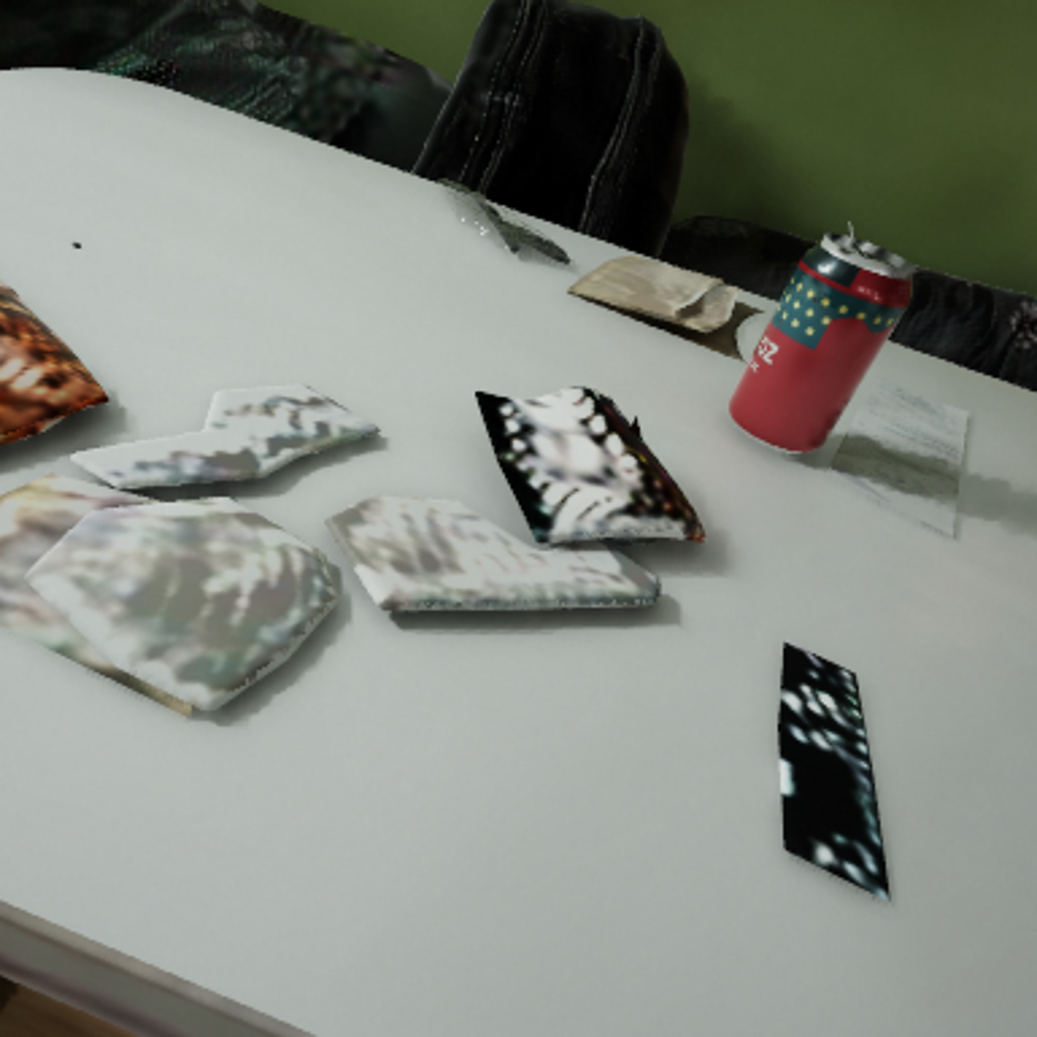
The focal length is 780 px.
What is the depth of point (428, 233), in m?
0.668
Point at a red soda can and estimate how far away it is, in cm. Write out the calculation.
Pixel: (827, 360)
Edges: (758, 441), (876, 246)
Apparent size = √((876 − 758)² + (441 − 246)²) = 228 px
Real size ≈ 13.3 cm
Depth = focal length × real size / apparent size = 780 × 13.3 / 228 = 45.5 cm
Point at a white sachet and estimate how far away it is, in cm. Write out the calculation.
Pixel: (274, 433)
Edges: (121, 444), (369, 423)
Apparent size = √((369 − 121)² + (444 − 423)²) = 249 px
Real size ≈ 11.1 cm
Depth = focal length × real size / apparent size = 780 × 11.1 / 249 = 34.8 cm
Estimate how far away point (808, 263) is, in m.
0.450
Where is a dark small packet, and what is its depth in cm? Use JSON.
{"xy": [573, 438], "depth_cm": 38.0}
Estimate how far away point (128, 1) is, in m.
1.187
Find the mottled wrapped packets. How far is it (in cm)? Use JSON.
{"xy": [117, 571], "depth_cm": 26.1}
